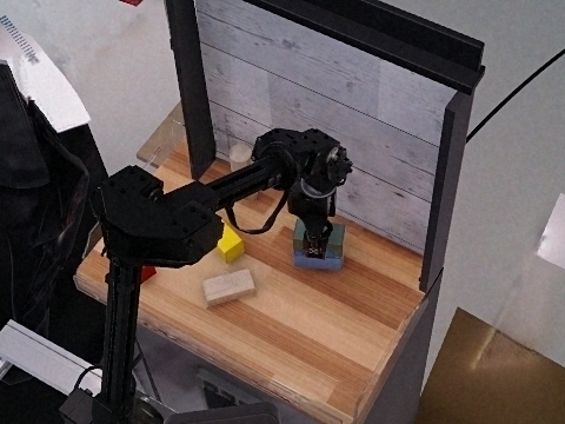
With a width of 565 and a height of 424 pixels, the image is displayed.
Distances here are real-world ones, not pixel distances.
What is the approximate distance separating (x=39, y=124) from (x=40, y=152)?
70 millimetres

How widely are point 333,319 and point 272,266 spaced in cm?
10.5

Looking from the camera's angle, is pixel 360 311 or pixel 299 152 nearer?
pixel 299 152

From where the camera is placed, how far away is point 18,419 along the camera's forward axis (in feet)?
4.981

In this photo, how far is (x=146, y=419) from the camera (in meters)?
1.007

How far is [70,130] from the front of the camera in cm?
142.4

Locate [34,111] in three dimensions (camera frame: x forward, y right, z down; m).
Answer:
(1.422, -0.355, -0.144)

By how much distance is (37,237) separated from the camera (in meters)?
1.327

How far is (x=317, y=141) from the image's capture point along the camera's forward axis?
39.87 inches

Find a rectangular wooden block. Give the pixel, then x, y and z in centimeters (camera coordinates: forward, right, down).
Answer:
[214, 296], at (119.1, -8.2, 10.2)

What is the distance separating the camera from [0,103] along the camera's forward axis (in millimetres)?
1407

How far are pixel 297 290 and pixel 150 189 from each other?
0.418m

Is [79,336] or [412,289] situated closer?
[412,289]

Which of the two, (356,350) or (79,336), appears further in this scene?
(79,336)

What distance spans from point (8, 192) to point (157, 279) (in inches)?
10.34

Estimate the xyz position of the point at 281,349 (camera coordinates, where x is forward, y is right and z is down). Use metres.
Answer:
(1.166, -0.001, 0.162)

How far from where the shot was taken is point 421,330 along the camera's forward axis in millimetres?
1293

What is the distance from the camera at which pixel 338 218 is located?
1.261m
